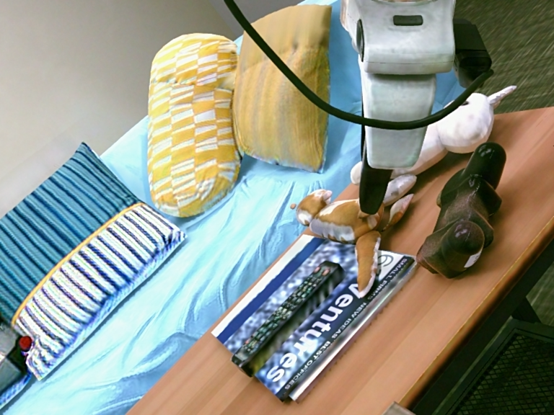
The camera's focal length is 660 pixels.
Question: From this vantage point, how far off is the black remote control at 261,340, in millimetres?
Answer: Somewhere near 750 millimeters.

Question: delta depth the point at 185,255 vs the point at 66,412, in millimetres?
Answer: The point at 185,255 is farther by 280 millimeters.

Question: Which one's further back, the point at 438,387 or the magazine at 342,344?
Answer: The magazine at 342,344 sits farther back.

